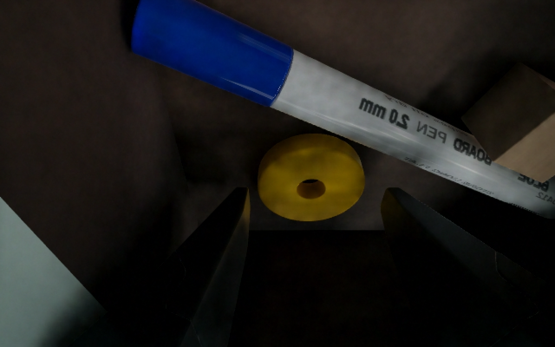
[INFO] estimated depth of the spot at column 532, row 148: 7.7 cm.
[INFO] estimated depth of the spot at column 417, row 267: 8.2 cm.
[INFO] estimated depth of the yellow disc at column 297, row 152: 9.4 cm.
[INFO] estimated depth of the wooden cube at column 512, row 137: 7.7 cm.
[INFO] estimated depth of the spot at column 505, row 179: 9.3 cm.
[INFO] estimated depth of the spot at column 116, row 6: 6.3 cm.
